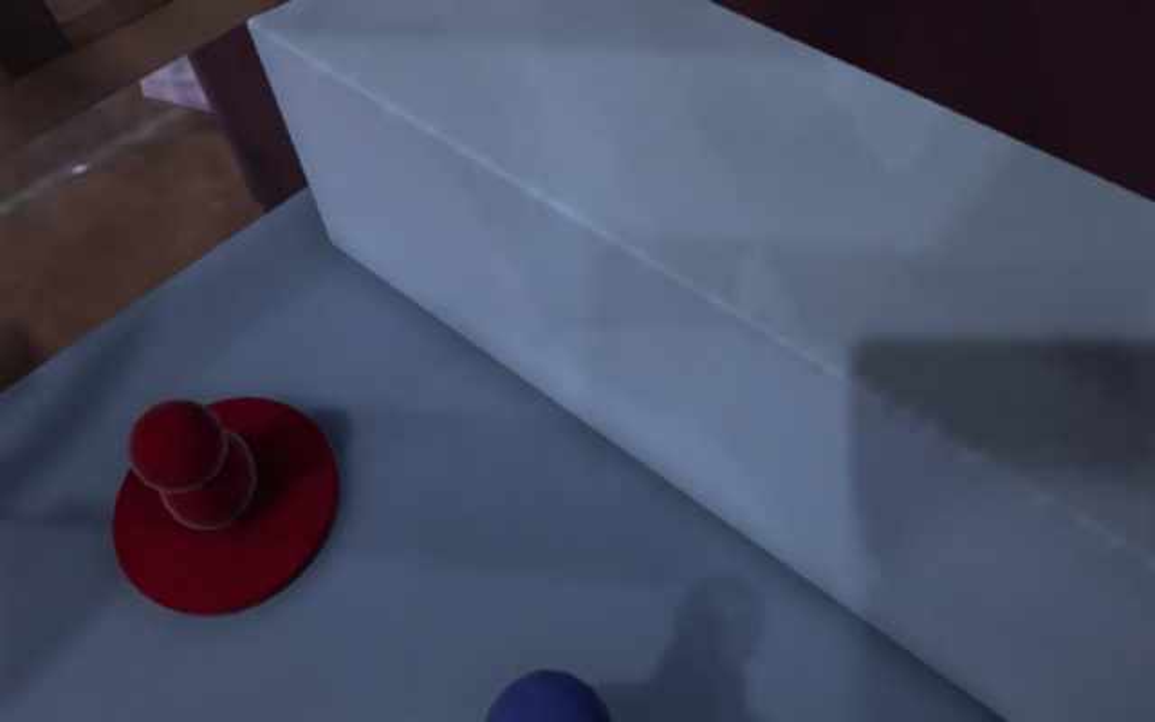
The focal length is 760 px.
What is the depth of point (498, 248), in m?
0.127
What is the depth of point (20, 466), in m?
0.146
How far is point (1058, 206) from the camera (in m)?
0.108
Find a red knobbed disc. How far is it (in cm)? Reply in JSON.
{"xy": [188, 497], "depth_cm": 12.4}
